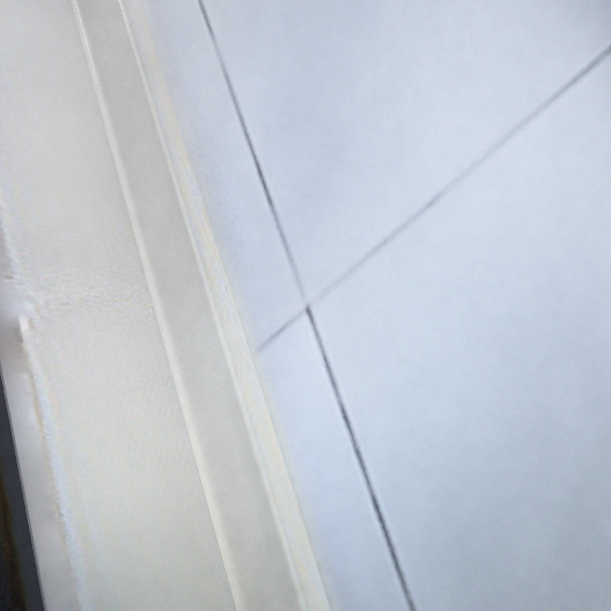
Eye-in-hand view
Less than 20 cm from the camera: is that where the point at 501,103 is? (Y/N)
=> N
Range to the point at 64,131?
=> Along the camera's viewing axis, the point at 64,131 is 55.1 cm out.
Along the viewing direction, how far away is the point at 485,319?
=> The point at 485,319 sits 36.2 cm from the camera.
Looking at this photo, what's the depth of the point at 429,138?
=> Looking through the camera, the point at 429,138 is about 39.0 cm away.
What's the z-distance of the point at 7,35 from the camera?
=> The point at 7,35 appears at a camera distance of 56.5 cm.
